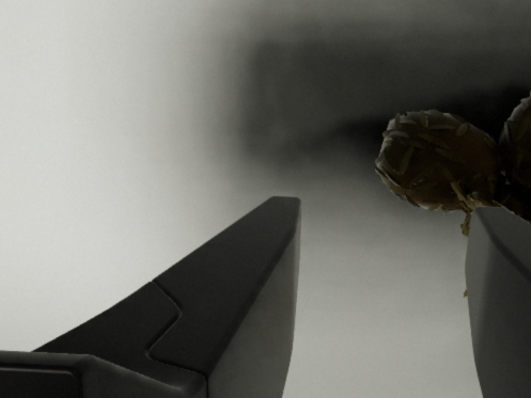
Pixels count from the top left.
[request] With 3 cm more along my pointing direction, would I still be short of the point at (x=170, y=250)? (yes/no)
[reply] yes
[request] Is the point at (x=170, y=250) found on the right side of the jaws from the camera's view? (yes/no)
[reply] no
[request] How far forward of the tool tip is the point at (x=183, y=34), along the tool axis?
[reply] 0.079 m.
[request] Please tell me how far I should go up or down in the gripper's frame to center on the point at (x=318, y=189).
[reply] Down: 0.028 m.
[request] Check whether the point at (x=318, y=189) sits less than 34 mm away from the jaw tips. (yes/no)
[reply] no
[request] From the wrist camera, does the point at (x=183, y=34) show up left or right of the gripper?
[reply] left
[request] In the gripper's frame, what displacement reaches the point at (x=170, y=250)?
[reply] Left: 0.047 m / down: 0.042 m / forward: 0.068 m.
